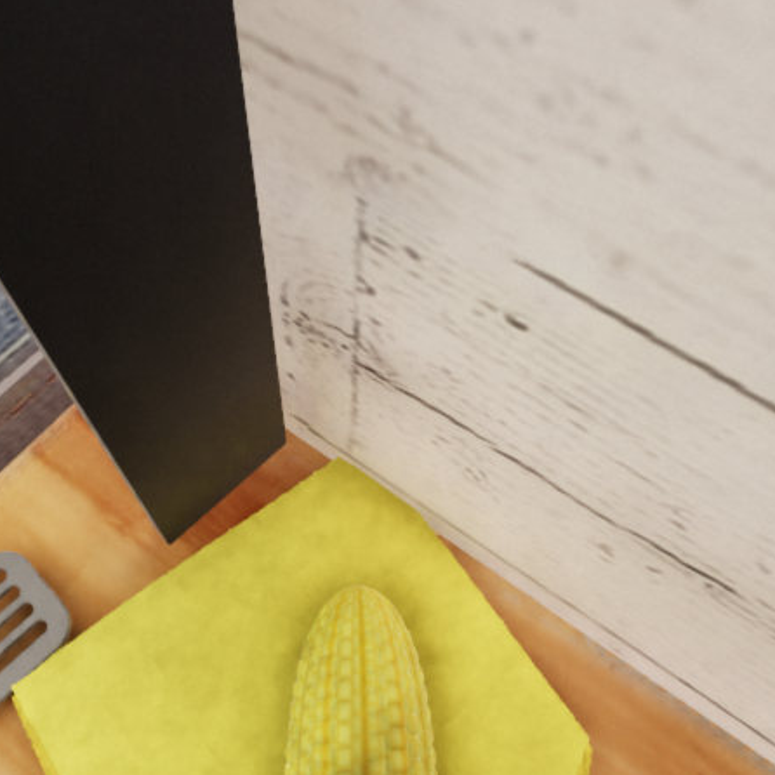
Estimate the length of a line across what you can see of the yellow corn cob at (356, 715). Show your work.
Real size ~ 3.1 cm
Opposite edges: (290, 715), (430, 715)
Apparent size = 430 - 290 = 140 px
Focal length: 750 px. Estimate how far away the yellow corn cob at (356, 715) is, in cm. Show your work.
Depth = focal length * real size / apparent size = 750 * 3.1 / 140 = 16.6 cm
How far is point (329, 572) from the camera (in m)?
0.197
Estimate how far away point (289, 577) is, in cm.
19.6
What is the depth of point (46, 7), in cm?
7.2
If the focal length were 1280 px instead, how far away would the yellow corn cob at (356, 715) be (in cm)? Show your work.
Depth = focal length * real size / apparent size = 1280 * 3.1 / 140 = 28.3 cm
